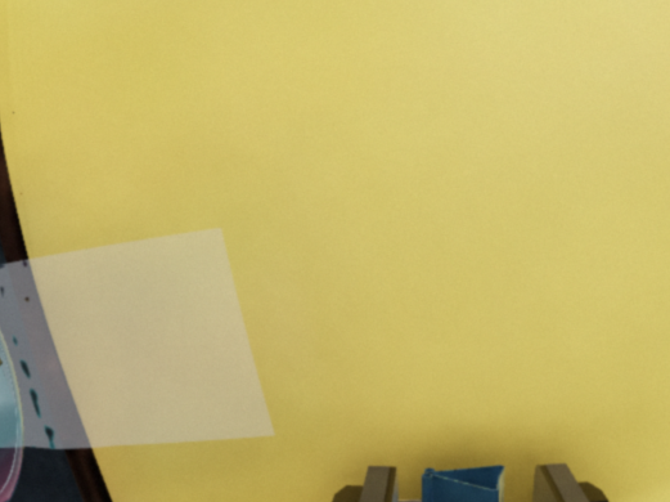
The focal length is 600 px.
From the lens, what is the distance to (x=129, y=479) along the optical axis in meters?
0.15

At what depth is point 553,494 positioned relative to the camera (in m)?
0.11

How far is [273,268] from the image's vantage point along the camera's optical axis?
14.3cm

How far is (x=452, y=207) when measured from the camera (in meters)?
0.14

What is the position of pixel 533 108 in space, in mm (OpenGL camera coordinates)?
(45, 33, -132)

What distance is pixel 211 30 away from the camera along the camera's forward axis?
141mm

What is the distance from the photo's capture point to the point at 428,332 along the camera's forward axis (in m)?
0.14

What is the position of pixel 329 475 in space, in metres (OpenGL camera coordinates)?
(-0.002, -0.056, -0.145)

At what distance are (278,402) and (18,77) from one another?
0.11 m

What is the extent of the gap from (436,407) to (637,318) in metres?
0.05

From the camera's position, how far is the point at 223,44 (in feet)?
0.46

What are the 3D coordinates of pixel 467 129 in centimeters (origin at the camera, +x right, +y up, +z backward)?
(3.0, 2.8, -13.4)

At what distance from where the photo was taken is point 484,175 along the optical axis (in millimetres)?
134

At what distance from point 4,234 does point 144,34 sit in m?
0.07

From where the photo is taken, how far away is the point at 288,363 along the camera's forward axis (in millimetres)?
144

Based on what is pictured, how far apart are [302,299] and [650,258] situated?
0.276ft
